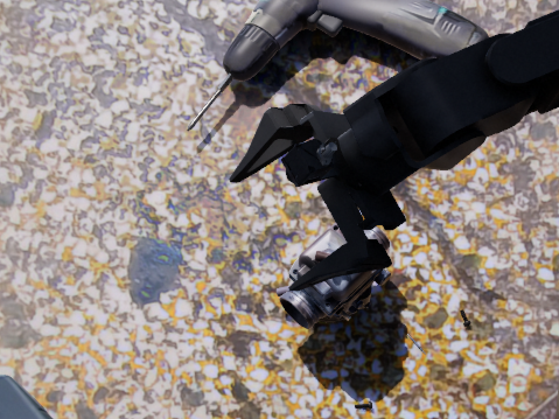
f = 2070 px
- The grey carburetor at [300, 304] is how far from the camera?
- Approximately 1.85 metres.
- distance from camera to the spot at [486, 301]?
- Approximately 1.93 metres.
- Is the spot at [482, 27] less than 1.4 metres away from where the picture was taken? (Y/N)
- N.
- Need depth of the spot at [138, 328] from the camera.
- Approximately 1.91 metres.
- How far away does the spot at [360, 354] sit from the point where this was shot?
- Approximately 1.91 metres.
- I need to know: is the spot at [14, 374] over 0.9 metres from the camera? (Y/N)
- Y.
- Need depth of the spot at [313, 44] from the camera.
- Approximately 2.02 metres.
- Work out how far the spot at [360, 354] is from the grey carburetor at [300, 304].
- Approximately 0.10 metres.
